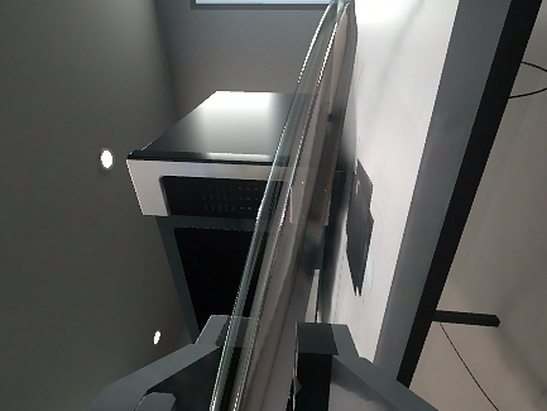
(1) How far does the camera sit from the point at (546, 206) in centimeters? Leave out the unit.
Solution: 97
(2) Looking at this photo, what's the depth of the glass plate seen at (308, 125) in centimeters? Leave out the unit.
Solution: 7
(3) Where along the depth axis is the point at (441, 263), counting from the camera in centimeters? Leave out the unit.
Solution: 26
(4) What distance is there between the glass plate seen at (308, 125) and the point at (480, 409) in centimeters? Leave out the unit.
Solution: 175
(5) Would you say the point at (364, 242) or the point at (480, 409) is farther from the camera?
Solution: point at (480, 409)
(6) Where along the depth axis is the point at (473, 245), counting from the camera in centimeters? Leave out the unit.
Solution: 137
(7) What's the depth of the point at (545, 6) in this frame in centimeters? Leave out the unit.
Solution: 102
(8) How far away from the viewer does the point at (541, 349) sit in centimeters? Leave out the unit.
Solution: 96
